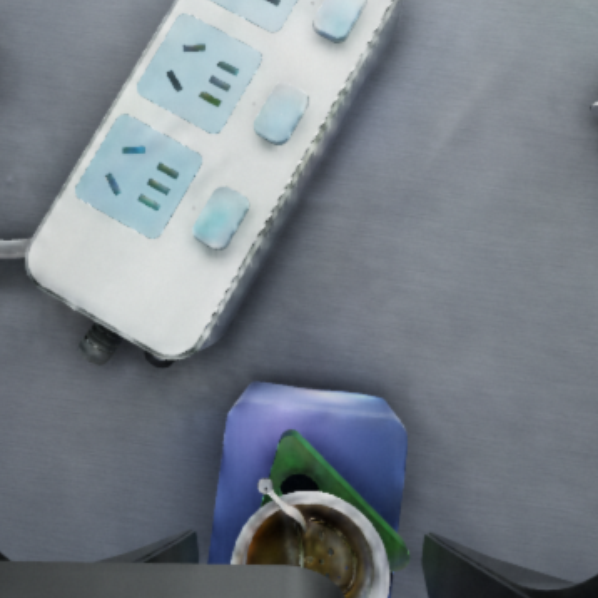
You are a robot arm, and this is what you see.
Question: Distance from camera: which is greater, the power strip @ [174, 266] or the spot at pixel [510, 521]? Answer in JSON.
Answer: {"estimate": "spot at pixel [510, 521]"}

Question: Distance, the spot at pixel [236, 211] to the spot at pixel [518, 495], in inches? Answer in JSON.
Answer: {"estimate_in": 6.0}

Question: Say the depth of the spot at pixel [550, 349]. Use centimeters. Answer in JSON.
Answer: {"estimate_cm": 20.8}

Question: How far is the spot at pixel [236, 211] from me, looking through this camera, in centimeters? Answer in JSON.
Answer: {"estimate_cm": 17.7}

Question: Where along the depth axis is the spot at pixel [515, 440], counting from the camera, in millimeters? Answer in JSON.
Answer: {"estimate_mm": 208}

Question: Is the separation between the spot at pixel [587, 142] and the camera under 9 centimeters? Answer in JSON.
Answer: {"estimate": false}

